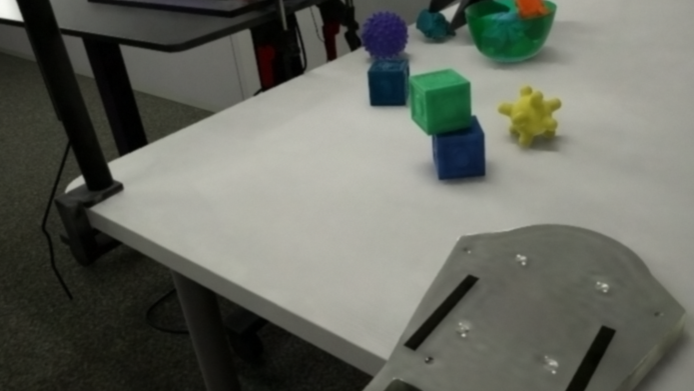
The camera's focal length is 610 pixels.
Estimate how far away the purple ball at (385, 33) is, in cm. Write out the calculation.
Physical size ≈ 8.1 cm
Edges: (368, 51), (400, 19)
Apparent size = √((400 − 368)² + (51 − 19)²) = 45 px
Distance = focal length × physical size / apparent size = 610 × 8.1 / 45 = 109.8 cm
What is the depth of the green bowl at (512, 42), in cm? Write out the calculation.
Physical size ≈ 13.2 cm
Edges: (469, 29), (551, 29)
Apparent size = 551 − 469 = 82 px
Distance = focal length × physical size / apparent size = 610 × 13.2 / 82 = 98.2 cm
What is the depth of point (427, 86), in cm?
66.4
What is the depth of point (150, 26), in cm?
102.3
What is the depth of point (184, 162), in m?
0.79
